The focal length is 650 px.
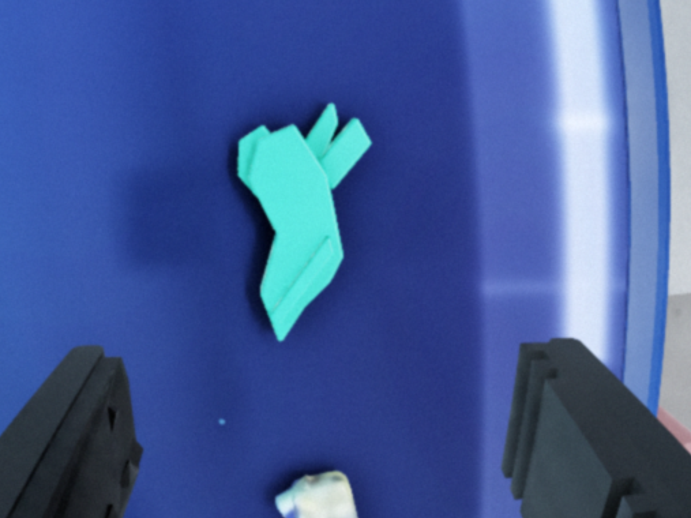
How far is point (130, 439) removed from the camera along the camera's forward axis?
2.52 inches

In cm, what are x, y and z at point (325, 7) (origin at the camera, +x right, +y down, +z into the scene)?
(-0.4, -5.4, 13.2)

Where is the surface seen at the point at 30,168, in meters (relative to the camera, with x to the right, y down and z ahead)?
(-0.069, -0.022, 0.131)

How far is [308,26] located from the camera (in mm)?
132

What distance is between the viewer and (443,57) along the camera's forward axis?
13.7cm

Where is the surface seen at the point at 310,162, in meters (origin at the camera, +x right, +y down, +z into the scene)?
(-0.007, -0.019, 0.130)

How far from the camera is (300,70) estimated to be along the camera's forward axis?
0.13 m

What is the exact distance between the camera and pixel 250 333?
0.474 ft

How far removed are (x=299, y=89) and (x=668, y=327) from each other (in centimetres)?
104.2

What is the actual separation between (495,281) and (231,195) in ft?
0.21

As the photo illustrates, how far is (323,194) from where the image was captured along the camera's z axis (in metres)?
0.13

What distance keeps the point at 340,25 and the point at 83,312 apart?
0.09m

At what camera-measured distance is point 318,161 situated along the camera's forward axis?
13.0 cm

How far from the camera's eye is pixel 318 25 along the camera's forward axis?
0.13 meters

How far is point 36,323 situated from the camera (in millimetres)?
138
